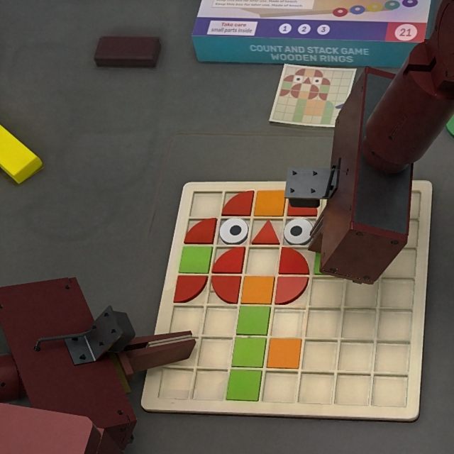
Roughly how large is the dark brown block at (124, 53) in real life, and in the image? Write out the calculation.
Physical span ≈ 6.4 cm
Endpoints: (95, 53), (160, 53)
Span in pixels = 160 - 95 = 65 px
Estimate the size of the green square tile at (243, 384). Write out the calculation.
Physical span ≈ 2.6 cm
Endpoints: (228, 384), (260, 386)
Span in pixels = sqrt((260 - 228)^2 + (386 - 384)^2) = 32 px
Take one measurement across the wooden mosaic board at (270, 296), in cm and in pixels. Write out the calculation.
Physical span ≈ 22.2 cm
Endpoints: (162, 292), (426, 302)
Span in pixels = sqrt((426 - 162)^2 + (302 - 292)^2) = 264 px
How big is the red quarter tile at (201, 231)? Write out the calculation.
Physical span ≈ 2.4 cm
Endpoints: (188, 231), (215, 231)
Span in pixels = 215 - 188 = 27 px
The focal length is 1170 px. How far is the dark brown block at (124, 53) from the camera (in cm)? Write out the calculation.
Distance = focal length * physical span / span in pixels = 1170 * 6.4 / 65 = 115.2 cm
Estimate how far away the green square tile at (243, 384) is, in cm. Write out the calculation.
Distance = focal length * physical span / span in pixels = 1170 * 2.6 / 32 = 95.1 cm
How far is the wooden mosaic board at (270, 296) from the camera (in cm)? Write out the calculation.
Distance = focal length * physical span / span in pixels = 1170 * 22.2 / 264 = 98.4 cm
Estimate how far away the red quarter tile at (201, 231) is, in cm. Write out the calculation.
Distance = focal length * physical span / span in pixels = 1170 * 2.4 / 27 = 104.0 cm
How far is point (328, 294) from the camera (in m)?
0.97
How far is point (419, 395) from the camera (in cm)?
90.7
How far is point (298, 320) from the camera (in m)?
0.96
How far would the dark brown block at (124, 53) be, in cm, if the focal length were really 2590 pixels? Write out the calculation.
Distance = focal length * physical span / span in pixels = 2590 * 6.4 / 65 = 255.0 cm
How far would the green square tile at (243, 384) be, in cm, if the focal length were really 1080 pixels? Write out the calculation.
Distance = focal length * physical span / span in pixels = 1080 * 2.6 / 32 = 87.8 cm
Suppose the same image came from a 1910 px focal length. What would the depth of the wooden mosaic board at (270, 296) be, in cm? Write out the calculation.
Distance = focal length * physical span / span in pixels = 1910 * 22.2 / 264 = 160.6 cm
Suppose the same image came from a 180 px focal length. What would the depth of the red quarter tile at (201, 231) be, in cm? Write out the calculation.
Distance = focal length * physical span / span in pixels = 180 * 2.4 / 27 = 16.0 cm
